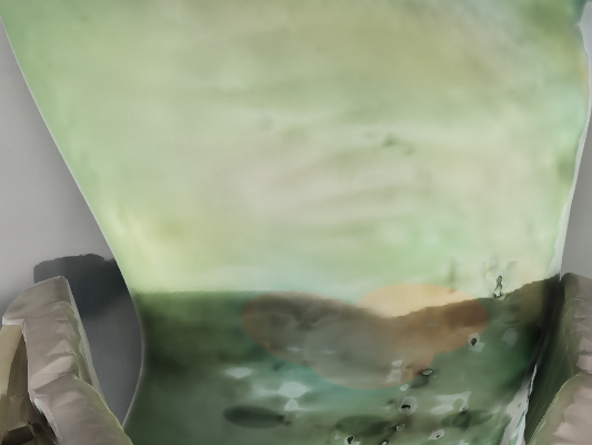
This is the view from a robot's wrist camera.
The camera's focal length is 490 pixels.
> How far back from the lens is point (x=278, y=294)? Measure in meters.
0.109
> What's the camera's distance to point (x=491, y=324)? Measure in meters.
0.117
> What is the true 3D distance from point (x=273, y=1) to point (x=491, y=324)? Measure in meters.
0.088
